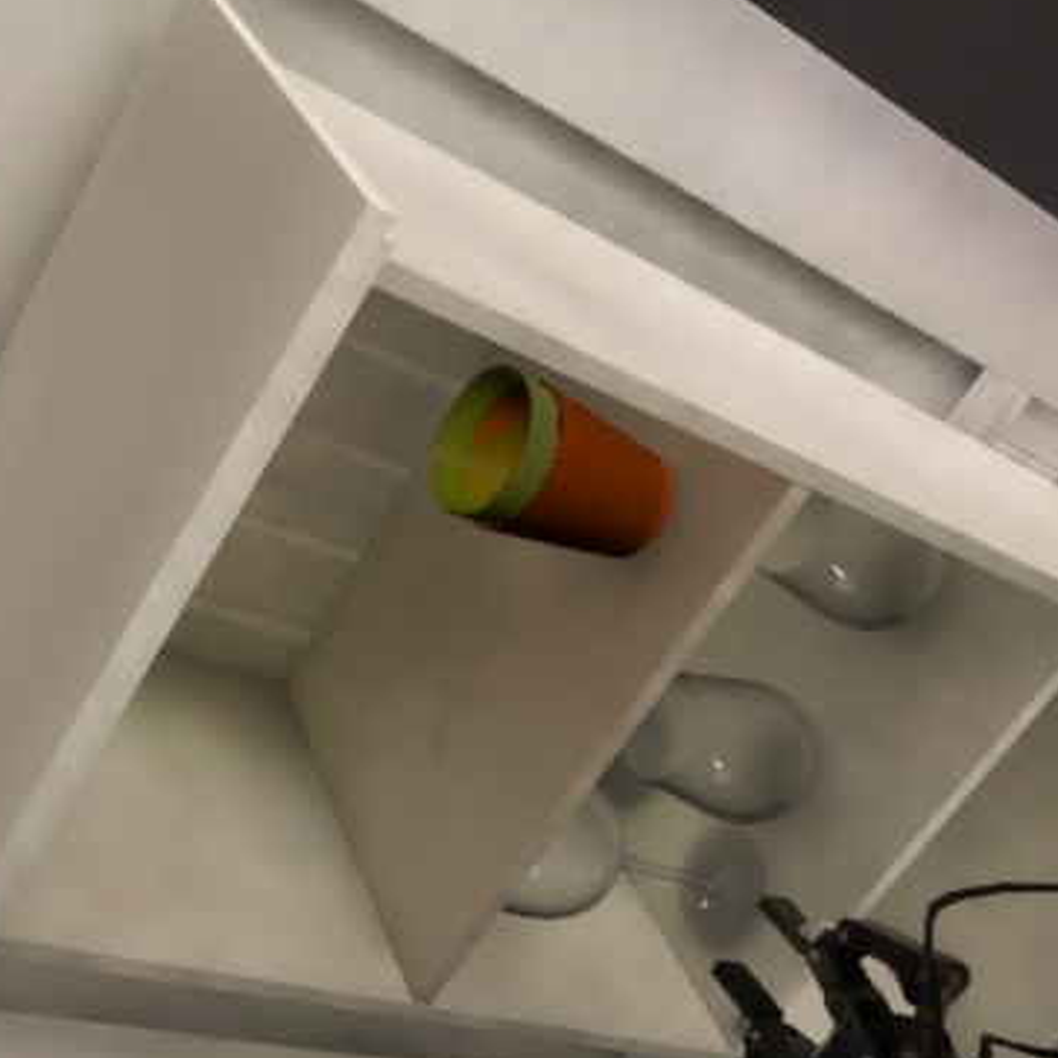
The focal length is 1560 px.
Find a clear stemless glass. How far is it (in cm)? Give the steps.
Position in the image: (749, 775)
Opposite edges: (695, 806), (759, 682)
Size in pixels = √((759 − 695)² + (806 − 682)²) = 140 px
Actual size ≈ 8.6 cm
Depth = focal length × actual size / size in pixels = 1560 × 8.6 / 140 = 95.8 cm
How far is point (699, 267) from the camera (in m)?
1.019
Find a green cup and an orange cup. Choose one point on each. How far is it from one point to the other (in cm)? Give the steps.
Green cup: pixel (472, 451), depth ≈ 78.5 cm
Orange cup: pixel (612, 501), depth ≈ 75.2 cm
Difference in the image plane ≈ 7.3 cm
Depth difference = 78.5 − 75.2 = 3.3 cm
Distance = √(difference in the image plane² + depth difference²) = √(7.3² + 3.3²) = 8.0 cm
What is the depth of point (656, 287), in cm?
89.1
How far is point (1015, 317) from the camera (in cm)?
111.7
